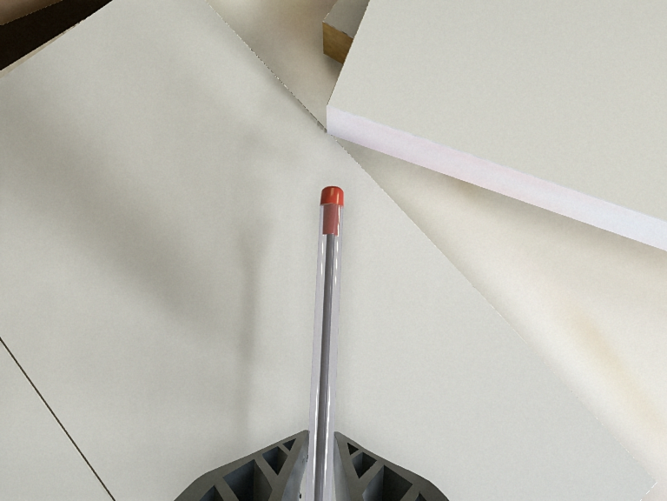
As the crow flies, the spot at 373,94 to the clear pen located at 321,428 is 0.096 m.
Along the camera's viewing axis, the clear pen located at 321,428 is 0.100 m out.
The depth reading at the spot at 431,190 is 0.150 m.
